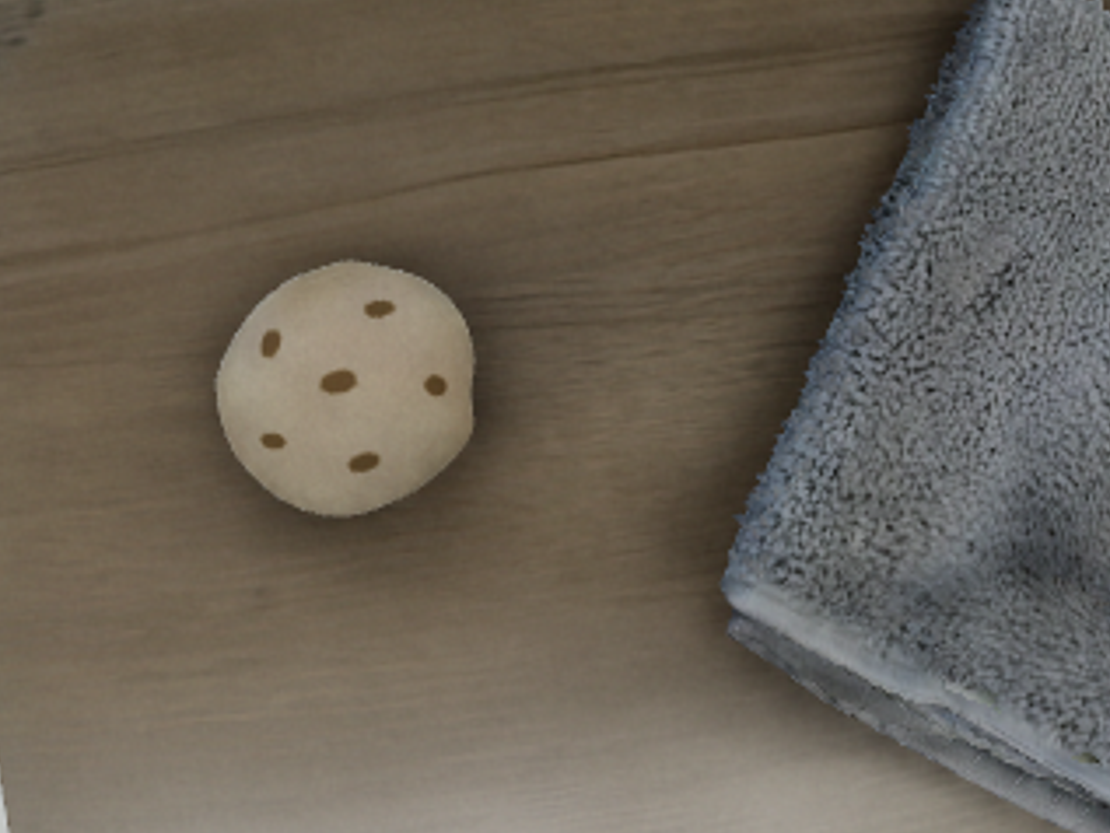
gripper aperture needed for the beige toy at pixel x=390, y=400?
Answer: 5.2 centimeters.
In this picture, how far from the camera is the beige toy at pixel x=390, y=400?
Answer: 25.1 centimeters.
